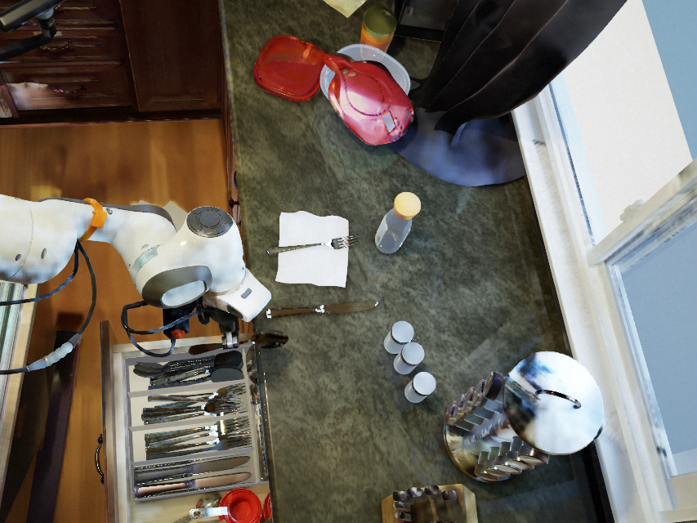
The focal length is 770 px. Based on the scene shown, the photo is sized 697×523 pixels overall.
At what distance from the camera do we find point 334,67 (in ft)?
5.44

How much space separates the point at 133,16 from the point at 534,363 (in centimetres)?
151.8

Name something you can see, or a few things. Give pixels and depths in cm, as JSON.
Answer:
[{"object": "large red lid", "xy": [386, 110], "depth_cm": 166.8}, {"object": "silver spice rack", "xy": [546, 380], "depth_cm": 122.9}, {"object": "white napkin", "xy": [334, 261], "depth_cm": 161.2}]

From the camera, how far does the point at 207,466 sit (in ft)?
5.08

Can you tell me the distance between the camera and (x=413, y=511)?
126.9 centimetres

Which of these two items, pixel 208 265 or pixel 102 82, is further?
pixel 102 82

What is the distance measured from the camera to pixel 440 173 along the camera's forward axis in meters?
1.73

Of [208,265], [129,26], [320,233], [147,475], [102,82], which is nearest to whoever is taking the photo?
[208,265]

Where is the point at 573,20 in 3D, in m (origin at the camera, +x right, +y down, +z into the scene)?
(0.378, -0.406, 1.307)

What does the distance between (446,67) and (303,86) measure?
12.74 inches

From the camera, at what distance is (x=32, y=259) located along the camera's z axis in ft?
3.22

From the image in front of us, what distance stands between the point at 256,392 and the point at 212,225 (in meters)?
0.56

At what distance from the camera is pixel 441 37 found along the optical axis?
6.055 ft

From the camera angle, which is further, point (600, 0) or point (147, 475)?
point (147, 475)

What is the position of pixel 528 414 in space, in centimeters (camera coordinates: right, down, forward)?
(27.9, 23.8, 120.6)

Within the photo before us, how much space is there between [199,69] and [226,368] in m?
1.18

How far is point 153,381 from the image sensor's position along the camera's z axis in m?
1.60

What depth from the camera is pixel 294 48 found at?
5.858ft
